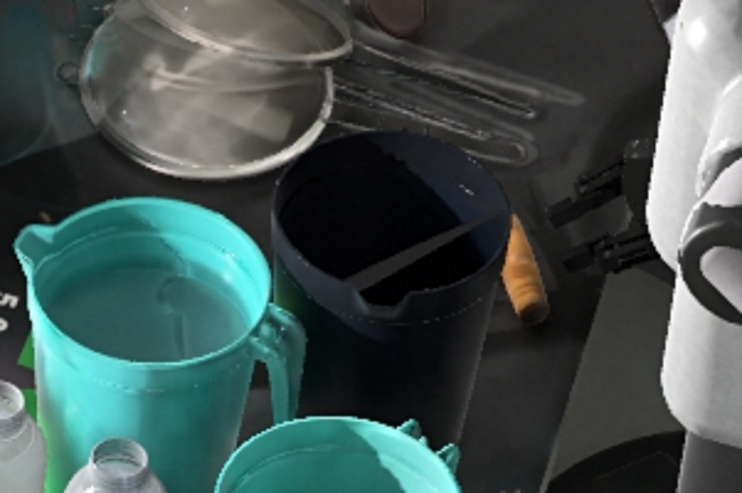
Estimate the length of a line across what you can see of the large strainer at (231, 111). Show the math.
Physical size ≈ 8.7 cm
Endpoints: (208, 179), (250, 61)
Size in pixels = √((250 - 208)² + (179 - 61)²) = 125 px
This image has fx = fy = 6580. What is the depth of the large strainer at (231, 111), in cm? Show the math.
Distance from the camera = focal length · physical size / size in pixels = 6580 · 8.7 / 125 = 458.0 cm
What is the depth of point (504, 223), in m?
4.234
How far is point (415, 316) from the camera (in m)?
4.174
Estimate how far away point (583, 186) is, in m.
4.385
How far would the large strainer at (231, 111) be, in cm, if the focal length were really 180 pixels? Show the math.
Distance from the camera = focal length · physical size / size in pixels = 180 · 8.7 / 125 = 12.5 cm
